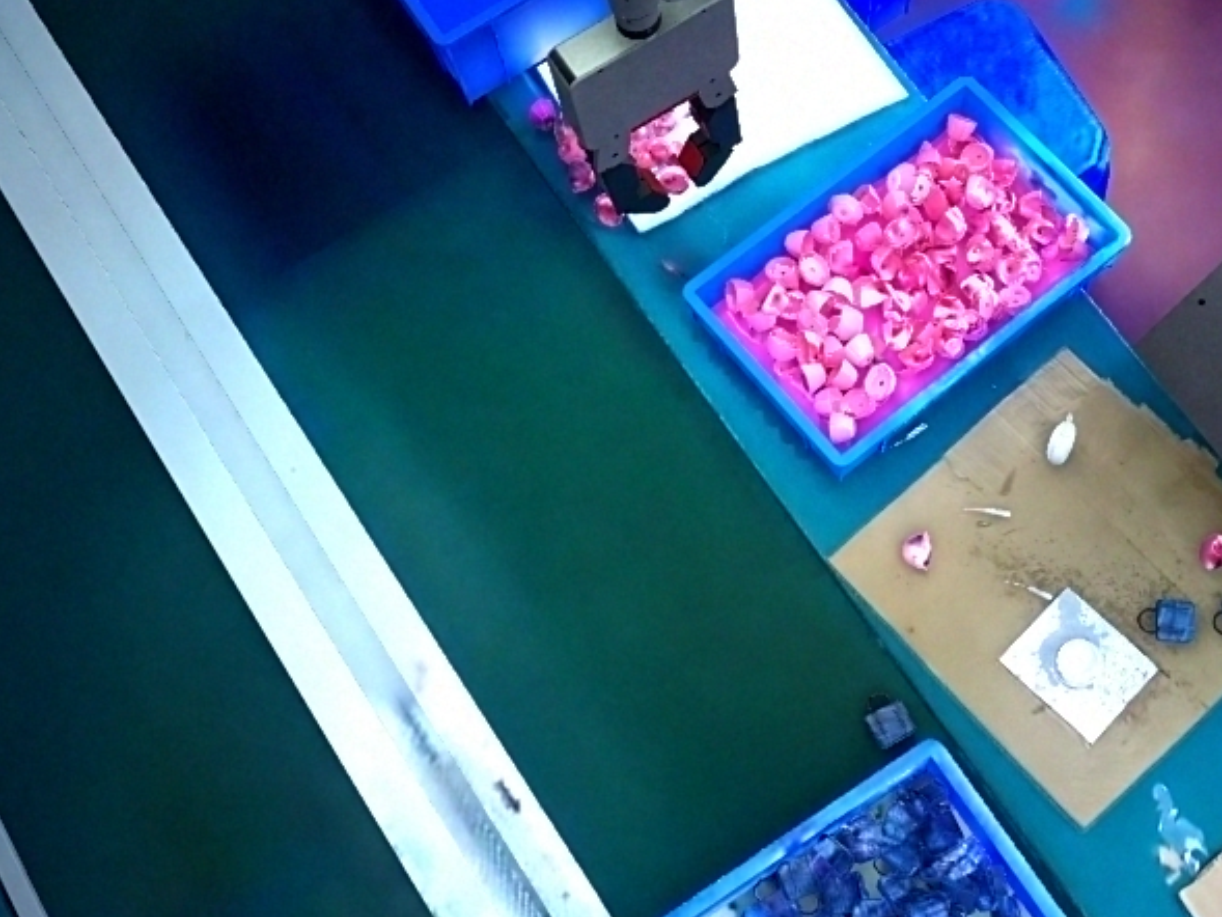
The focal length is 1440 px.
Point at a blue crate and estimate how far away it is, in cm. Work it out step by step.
Location: (1036, 158)
Opposite edges: (759, 387), (1051, 152)
Size in the image = sqrt((1051 - 759)^2 + (387 - 152)^2) = 375 px
Physical size ≈ 40.3 cm
Distance from the camera = focal length * physical size / size in the image = 1440 * 40.3 / 375 = 154.8 cm
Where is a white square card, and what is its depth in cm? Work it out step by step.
Location: (1038, 671)
Opposite edges: (1033, 624), (1124, 706)
Size in the image = sqrt((1124 - 1033)^2 + (706 - 624)^2) = 122 px
Physical size ≈ 11.8 cm
Distance from the camera = focal length * physical size / size in the image = 1440 * 11.8 / 122 = 139.3 cm
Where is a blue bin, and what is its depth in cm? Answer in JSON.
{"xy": [959, 795], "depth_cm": 136.2}
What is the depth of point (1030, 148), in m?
1.527
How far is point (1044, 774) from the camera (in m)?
1.410
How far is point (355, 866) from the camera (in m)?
1.458
